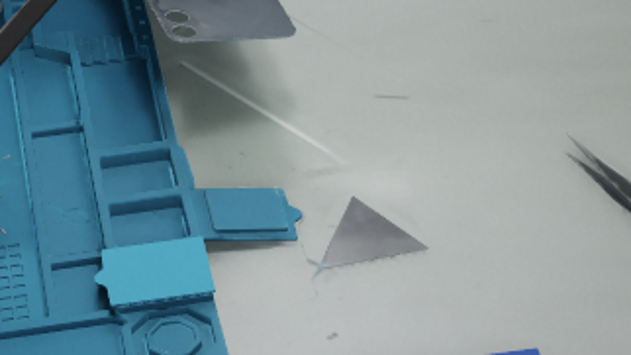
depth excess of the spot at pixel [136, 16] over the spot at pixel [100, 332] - 7 inches
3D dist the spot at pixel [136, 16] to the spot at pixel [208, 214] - 7 inches
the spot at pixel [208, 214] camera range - 44 inches
